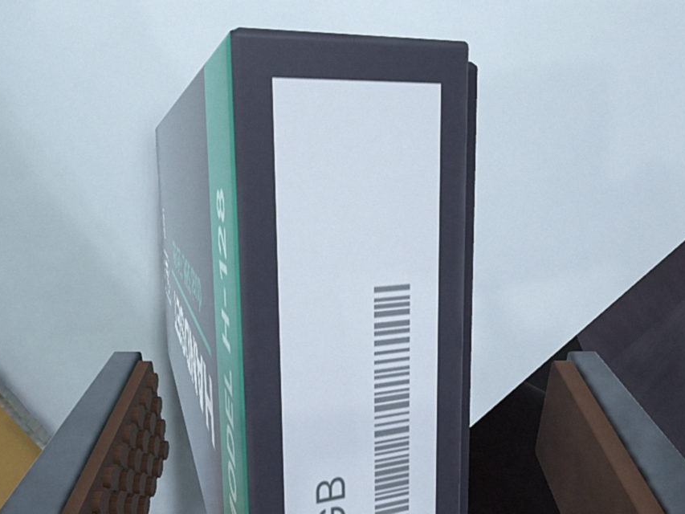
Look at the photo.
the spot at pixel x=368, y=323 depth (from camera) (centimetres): 9.3
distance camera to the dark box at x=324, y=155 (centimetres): 8.6
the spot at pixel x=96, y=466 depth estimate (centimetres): 7.6
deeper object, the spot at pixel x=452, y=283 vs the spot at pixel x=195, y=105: spot at pixel x=195, y=105
